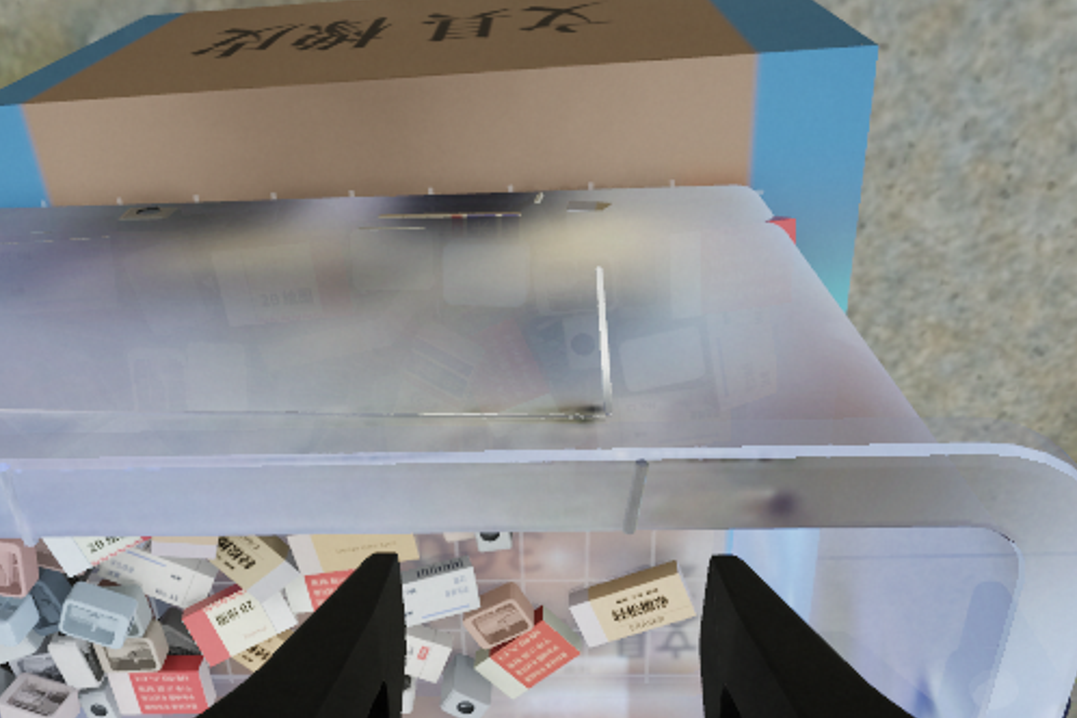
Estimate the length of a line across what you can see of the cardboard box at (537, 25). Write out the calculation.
Real size ≈ 32.3 cm
Opposite edges: (58, 59), (821, 5)
Size in the image = √((821 − 58)² + (59 − 5)²) = 765 px
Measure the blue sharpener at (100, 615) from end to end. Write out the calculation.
Real size ≈ 3.0 cm
Opposite edges: (62, 603), (131, 626)
Size in the image = √((131 − 62)² + (626 − 603)²) = 73 px
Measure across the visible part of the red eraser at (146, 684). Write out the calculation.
Real size ≈ 4.7 cm
Opposite edges: (110, 684), (211, 684)
Size in the image = 211 − 110 = 101 px
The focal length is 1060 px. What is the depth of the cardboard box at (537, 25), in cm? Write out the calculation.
Depth = focal length × real size ÷ size in the image = 1060 × 32.3 ÷ 765 = 44.8 cm
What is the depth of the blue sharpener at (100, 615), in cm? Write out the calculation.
Depth = focal length × real size ÷ size in the image = 1060 × 3.0 ÷ 73 = 43.6 cm
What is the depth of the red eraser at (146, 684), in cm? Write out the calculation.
Depth = focal length × real size ÷ size in the image = 1060 × 4.7 ÷ 101 = 49.3 cm
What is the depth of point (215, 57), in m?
0.432
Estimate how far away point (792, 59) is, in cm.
35.8
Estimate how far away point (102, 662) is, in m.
0.485
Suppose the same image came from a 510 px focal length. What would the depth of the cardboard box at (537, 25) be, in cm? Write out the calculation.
Depth = focal length × real size ÷ size in the image = 510 × 32.3 ÷ 765 = 21.5 cm
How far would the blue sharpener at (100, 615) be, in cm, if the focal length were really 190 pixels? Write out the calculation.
Depth = focal length × real size ÷ size in the image = 190 × 3.0 ÷ 73 = 7.8 cm
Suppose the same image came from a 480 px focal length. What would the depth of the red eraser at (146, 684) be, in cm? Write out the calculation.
Depth = focal length × real size ÷ size in the image = 480 × 4.7 ÷ 101 = 22.3 cm
